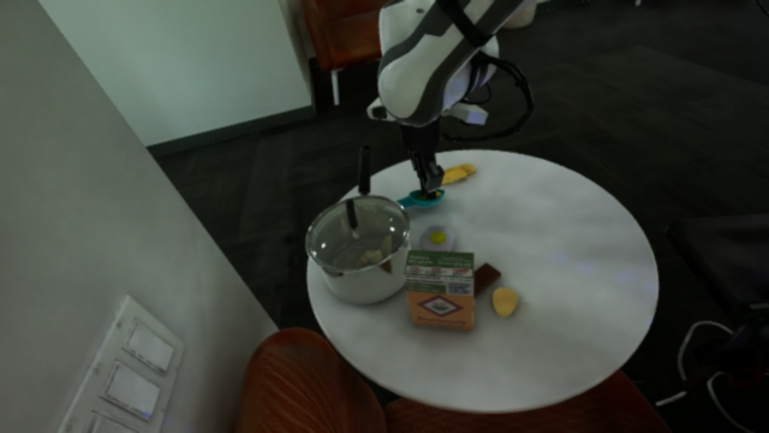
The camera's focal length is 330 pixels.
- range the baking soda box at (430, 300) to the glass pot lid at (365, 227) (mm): 153
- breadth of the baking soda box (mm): 88
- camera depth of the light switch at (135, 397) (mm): 325
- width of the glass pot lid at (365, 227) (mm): 165
